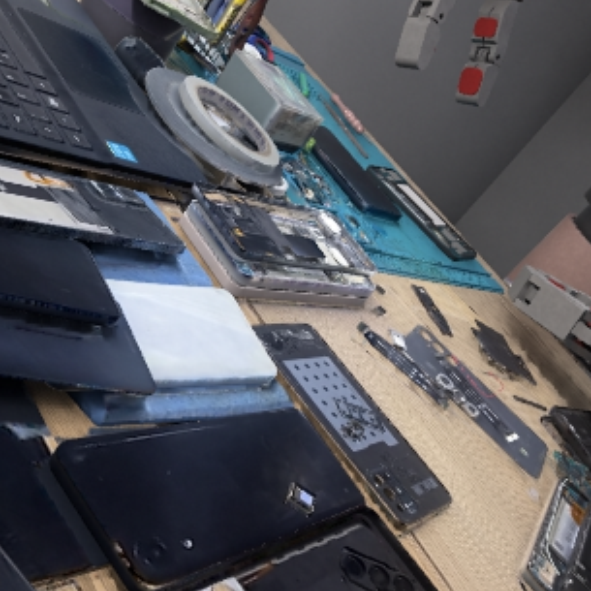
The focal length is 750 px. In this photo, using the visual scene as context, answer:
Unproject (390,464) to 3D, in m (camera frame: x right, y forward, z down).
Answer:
(0.060, 0.462, 0.107)

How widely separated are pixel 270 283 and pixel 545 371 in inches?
15.72

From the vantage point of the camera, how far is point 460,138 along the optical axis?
2609 mm

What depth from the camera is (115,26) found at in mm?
685

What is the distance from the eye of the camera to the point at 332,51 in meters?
1.966

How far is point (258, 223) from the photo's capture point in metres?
0.565

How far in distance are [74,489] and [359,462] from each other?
0.647 feet

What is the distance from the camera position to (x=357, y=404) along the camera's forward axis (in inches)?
19.53

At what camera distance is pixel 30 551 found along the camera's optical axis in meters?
0.267

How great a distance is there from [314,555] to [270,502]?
0.033 meters

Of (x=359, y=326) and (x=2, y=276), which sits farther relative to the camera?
(x=359, y=326)

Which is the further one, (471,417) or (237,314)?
(471,417)

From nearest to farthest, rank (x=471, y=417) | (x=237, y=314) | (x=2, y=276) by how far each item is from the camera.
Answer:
(x=2, y=276)
(x=237, y=314)
(x=471, y=417)

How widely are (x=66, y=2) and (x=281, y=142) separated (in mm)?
223

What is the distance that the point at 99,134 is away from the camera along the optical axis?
52.0 cm

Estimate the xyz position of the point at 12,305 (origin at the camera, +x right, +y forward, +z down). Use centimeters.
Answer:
(-12.3, 32.6, 0.5)

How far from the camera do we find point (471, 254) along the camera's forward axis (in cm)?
90.7
